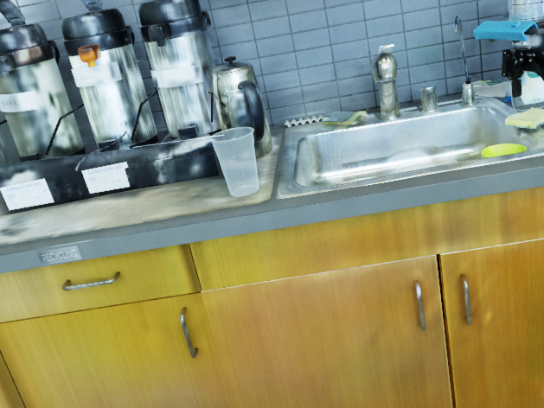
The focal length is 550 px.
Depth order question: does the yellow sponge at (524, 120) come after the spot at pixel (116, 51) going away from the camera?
no
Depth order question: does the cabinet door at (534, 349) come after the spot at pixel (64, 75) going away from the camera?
no
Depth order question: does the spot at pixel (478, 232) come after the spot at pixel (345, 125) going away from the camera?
no
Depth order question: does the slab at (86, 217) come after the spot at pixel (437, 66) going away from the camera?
no
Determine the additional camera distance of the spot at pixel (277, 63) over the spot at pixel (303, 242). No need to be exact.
0.4 m
